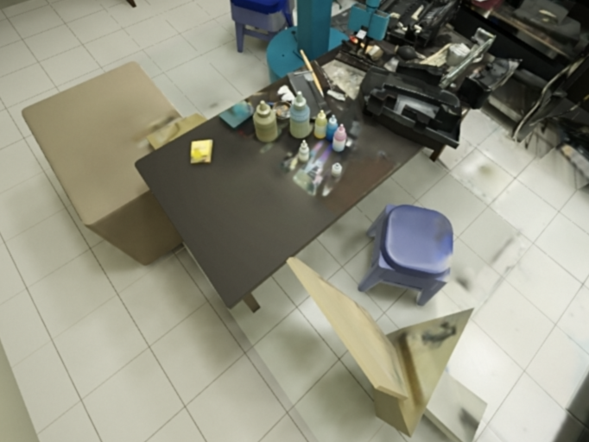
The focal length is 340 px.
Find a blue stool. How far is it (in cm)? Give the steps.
Location: (413, 246)
Edges: (373, 248), (452, 261)
Span in pixels = √((452 − 373)² + (261 − 248)²) = 80 px
True span ≈ 32.0 cm
Depth = focal length × true span ÷ span in pixels = 340 × 32.0 ÷ 80 = 136.0 cm
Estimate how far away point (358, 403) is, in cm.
141.0
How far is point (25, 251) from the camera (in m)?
1.638
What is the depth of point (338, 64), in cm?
138.7
